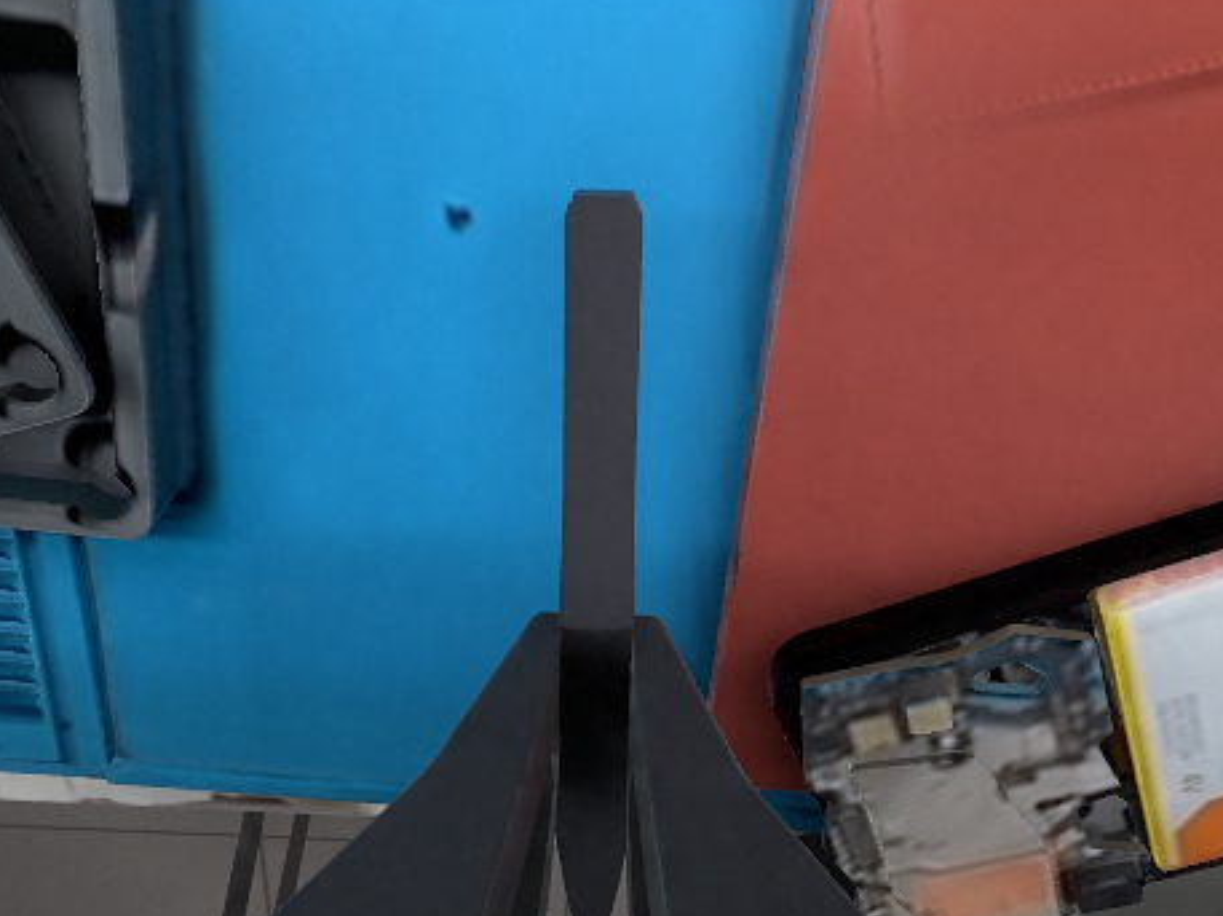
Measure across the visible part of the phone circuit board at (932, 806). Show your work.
Actual size ≈ 4.5 cm
Edges: (821, 835), (1107, 761)
Size in the image = √((1107 − 821)² + (835 − 761)²) = 295 px
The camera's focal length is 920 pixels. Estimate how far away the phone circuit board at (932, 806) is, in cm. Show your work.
Distance from the camera = focal length × actual size ÷ size in the image = 920 × 4.5 ÷ 295 = 14.0 cm
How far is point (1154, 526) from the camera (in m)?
0.132
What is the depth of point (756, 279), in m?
0.125
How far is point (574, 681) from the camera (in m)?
0.101
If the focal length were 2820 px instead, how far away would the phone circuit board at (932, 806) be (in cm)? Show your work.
Distance from the camera = focal length × actual size ÷ size in the image = 2820 × 4.5 ÷ 295 = 43.0 cm
